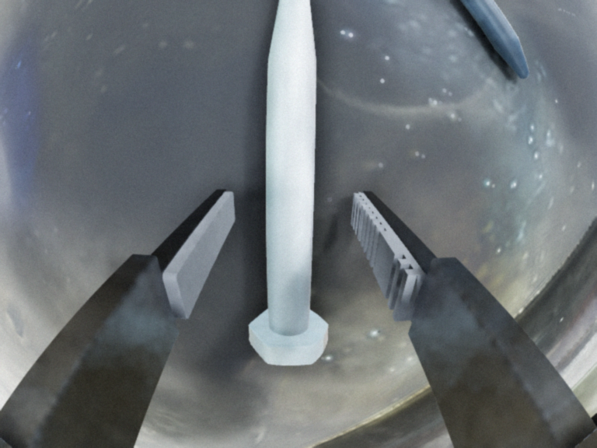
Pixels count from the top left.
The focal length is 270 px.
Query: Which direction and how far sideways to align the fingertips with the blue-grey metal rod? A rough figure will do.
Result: 9 centimetres right or so.
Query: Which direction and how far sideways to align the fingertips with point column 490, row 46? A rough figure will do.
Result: 10 centimetres right or so.
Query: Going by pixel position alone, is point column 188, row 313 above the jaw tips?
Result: No.
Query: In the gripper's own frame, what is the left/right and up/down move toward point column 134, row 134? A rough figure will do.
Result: Move 7 centimetres left and 3 centimetres up.
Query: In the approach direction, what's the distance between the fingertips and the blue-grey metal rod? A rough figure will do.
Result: Estimated 1 centimetre.
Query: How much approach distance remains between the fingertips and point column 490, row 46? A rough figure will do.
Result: 2 centimetres or so.
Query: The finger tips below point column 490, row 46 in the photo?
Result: Yes.
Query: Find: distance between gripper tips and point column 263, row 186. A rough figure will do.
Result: Around 2 centimetres, I'd say.
